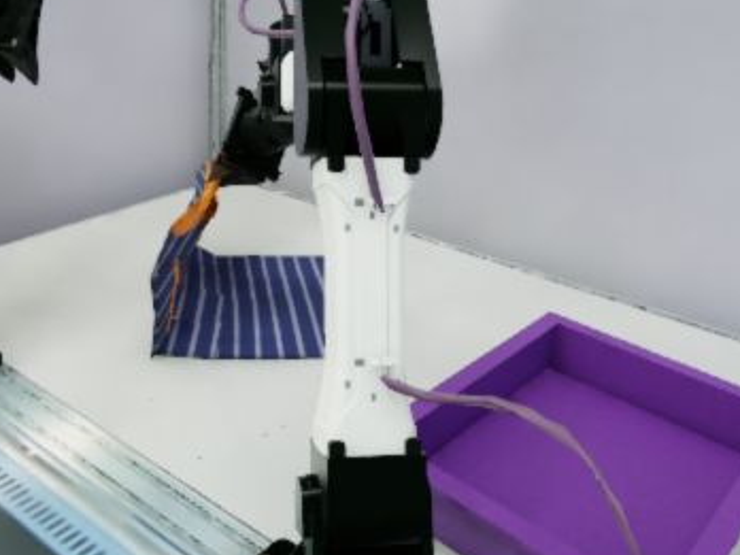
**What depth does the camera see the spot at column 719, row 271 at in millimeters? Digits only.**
1087

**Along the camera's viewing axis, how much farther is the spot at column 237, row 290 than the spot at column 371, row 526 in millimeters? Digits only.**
566

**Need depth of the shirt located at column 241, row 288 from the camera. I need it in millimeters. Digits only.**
1047

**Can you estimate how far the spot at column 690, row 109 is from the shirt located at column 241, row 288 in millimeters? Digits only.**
667

